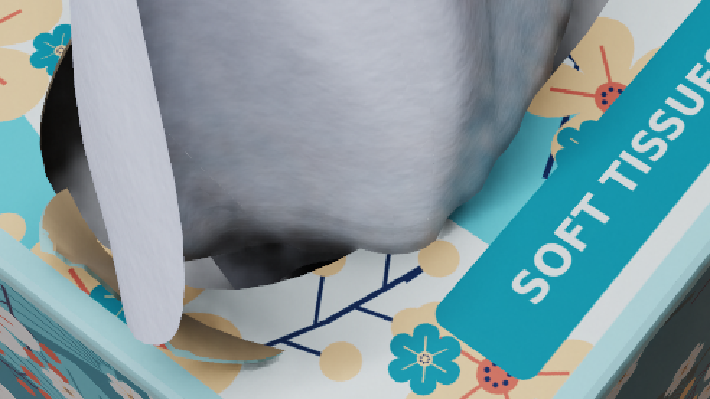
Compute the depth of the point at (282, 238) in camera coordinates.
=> Approximately 19.9 cm.
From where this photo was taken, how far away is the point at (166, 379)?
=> Approximately 18.8 cm.
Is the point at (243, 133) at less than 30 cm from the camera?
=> Yes.
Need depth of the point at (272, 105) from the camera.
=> Approximately 17.6 cm.
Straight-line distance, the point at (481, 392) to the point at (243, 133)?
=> Approximately 3.9 cm.
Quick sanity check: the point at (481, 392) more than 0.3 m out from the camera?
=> No.
